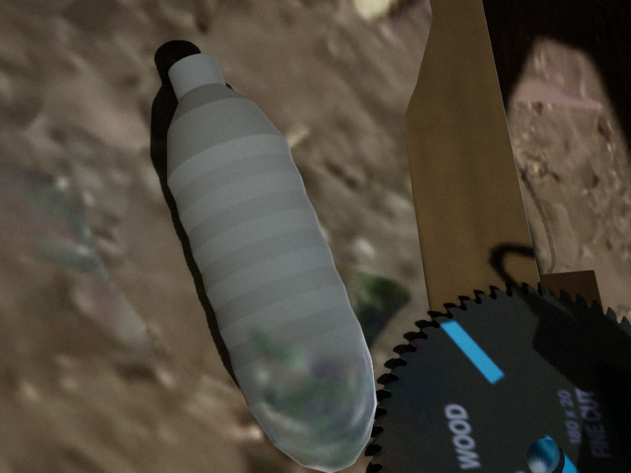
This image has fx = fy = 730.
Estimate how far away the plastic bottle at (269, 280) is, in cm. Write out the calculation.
True size ≈ 21.1 cm
Edge pixels: (182, 58), (344, 468)
Size in pixels = √((344 − 182)² + (468 − 58)²) = 441 px
Depth = focal length × true size / size in pixels = 730 × 21.1 / 441 = 34.9 cm
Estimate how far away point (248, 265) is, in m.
0.325
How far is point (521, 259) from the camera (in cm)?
40.6
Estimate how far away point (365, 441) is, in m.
0.329
